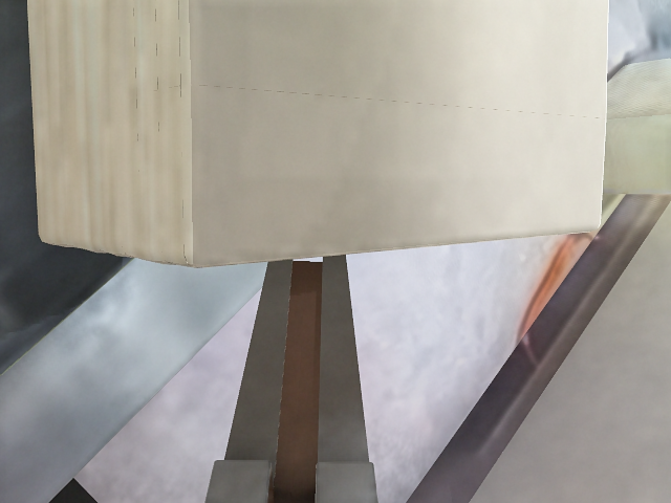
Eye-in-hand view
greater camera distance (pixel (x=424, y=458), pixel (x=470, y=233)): pixel (x=424, y=458)
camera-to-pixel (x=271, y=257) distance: 8.1 cm
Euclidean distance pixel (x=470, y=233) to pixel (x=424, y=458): 139.9 cm
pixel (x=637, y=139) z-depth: 155.6 cm
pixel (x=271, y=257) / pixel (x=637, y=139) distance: 162.0 cm
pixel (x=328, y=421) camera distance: 9.2 cm
